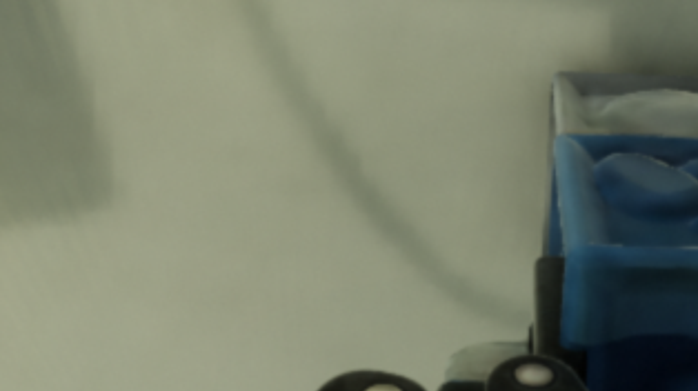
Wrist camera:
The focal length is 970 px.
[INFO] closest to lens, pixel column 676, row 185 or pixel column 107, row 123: Pixel column 676, row 185
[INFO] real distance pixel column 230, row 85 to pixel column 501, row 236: 7.9 centimetres
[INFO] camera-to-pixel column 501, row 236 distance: 25.0 centimetres
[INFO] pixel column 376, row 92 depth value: 24.2 centimetres
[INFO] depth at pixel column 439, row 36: 23.5 centimetres
